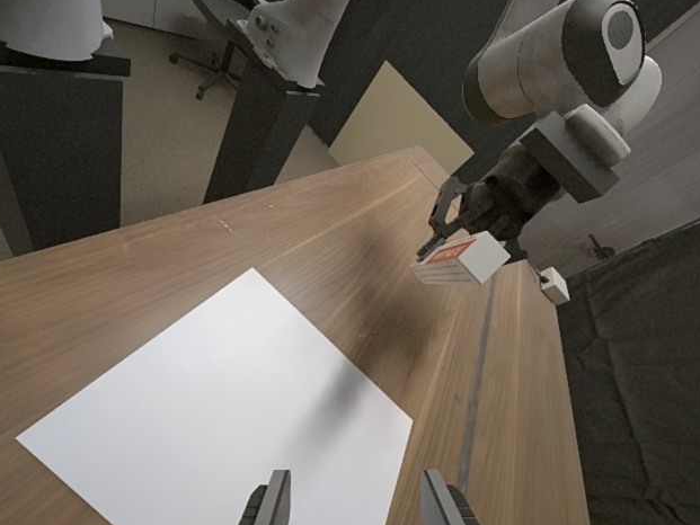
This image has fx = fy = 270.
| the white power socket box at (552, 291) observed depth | 0.918 meters |
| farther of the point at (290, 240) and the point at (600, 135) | the point at (290, 240) |
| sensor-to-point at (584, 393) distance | 0.717 meters |
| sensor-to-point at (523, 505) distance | 0.379 meters |
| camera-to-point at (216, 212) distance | 0.348 meters |
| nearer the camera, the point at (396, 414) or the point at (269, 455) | the point at (269, 455) |
